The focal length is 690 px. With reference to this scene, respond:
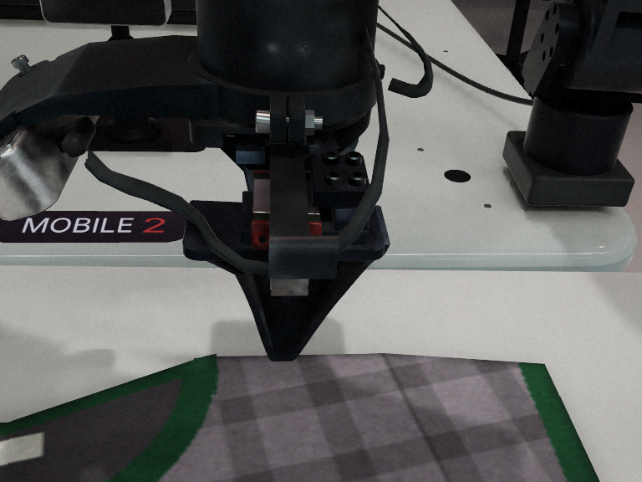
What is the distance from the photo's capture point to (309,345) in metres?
0.337

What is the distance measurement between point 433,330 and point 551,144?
160 mm

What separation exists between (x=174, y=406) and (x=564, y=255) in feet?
0.844

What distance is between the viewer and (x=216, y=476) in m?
0.266

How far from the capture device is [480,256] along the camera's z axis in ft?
1.378

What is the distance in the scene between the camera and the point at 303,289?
176 mm

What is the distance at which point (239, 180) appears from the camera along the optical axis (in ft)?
1.537

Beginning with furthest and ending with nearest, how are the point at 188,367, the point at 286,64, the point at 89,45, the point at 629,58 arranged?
the point at 629,58, the point at 188,367, the point at 89,45, the point at 286,64

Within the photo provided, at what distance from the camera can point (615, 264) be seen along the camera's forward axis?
0.432 metres

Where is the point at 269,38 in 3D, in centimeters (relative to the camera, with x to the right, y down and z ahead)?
(-1.5, -5.8, 19.8)

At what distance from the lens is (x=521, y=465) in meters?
0.274

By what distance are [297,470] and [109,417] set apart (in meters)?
0.082

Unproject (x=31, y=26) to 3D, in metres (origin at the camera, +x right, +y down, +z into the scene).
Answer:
(-0.301, -0.223, 0.731)

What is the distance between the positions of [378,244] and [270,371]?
0.128 metres

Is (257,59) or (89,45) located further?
(89,45)

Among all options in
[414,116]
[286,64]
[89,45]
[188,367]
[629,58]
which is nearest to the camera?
[286,64]

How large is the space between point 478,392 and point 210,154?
0.277 m

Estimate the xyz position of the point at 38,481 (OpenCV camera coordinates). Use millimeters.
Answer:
(-105, 90, 262)

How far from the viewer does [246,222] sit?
8.09 inches

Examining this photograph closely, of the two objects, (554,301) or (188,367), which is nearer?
(188,367)

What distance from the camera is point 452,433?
11.29 inches

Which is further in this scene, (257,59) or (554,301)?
(554,301)

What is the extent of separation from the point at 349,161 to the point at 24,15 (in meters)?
0.655
